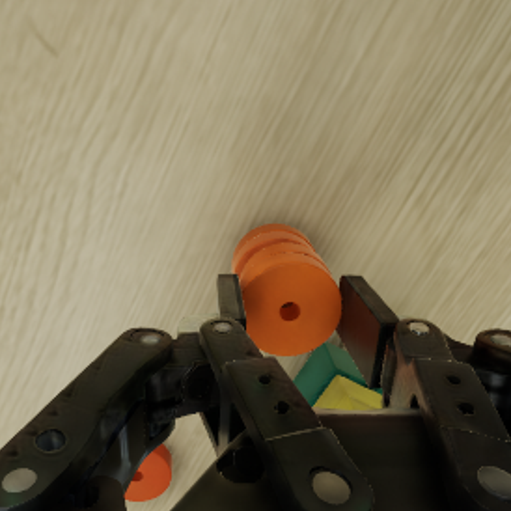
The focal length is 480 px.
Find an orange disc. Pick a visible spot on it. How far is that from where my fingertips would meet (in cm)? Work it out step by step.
Where the fingertips would meet: at (286, 299), depth ≈ 17.1 cm
Orange disc: at (276, 325), depth ≈ 16.6 cm
Forward = object depth - fingertip depth = 16.6 - 17.1 = -0.5 cm
Right of the fingertips ≈ -0.4 cm
Down from the fingertips ≈ 0.8 cm
Total distance = √(forward² + right² + down²) = √((-0.5)² + (-0.4)² + 0.8²) = 1.0 cm
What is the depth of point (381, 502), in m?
0.076
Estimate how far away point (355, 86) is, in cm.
18.6
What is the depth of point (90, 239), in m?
0.209
